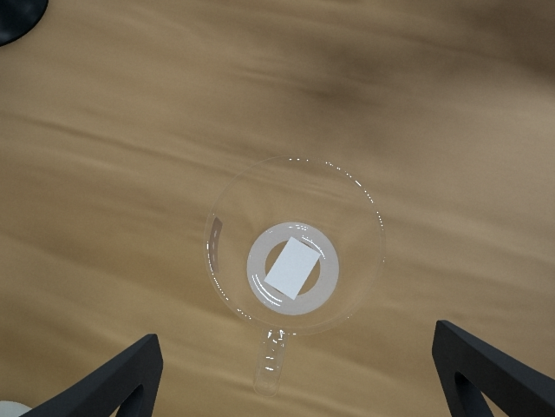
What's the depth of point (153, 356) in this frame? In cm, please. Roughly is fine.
11 cm
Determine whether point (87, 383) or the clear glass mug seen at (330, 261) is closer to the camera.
Point (87, 383)
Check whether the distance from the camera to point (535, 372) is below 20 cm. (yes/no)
Yes
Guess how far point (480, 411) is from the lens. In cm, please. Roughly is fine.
9 cm
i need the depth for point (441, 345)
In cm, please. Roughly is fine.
10 cm
